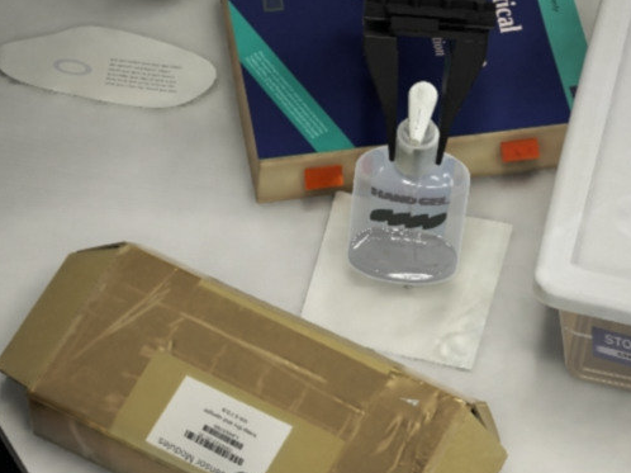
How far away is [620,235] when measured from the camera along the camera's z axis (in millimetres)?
1594

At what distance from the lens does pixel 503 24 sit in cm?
179.5

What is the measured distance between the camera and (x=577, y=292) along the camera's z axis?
156.3 cm

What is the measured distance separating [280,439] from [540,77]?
1.133 feet

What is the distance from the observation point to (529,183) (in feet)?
5.802

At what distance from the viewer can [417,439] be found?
1.576 metres

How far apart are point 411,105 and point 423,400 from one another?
183 mm

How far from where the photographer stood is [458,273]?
172.1cm

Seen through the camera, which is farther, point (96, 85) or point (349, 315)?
point (96, 85)

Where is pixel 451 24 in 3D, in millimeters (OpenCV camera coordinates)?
(83, -130, 1583)

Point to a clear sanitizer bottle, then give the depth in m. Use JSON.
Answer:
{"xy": [428, 236], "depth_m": 1.642}

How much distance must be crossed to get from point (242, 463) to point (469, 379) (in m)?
0.180

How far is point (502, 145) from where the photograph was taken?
1746 millimetres

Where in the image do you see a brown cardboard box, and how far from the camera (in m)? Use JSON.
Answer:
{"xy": [145, 367], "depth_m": 1.609}

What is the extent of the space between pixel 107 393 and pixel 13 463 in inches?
35.21

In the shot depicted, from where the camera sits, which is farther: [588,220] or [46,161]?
[46,161]

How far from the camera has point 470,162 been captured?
175.7cm

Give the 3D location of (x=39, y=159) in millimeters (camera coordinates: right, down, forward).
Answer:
(-189, -53, 1778)
